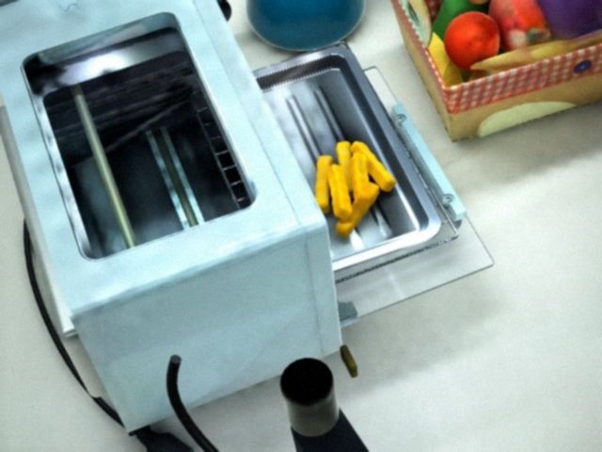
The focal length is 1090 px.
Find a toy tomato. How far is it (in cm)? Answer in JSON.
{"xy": [461, 42], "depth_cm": 99.2}
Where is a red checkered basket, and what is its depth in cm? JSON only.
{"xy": [416, 16], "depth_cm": 96.1}
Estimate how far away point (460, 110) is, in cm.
95.7
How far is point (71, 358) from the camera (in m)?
0.76
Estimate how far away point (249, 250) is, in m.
0.72
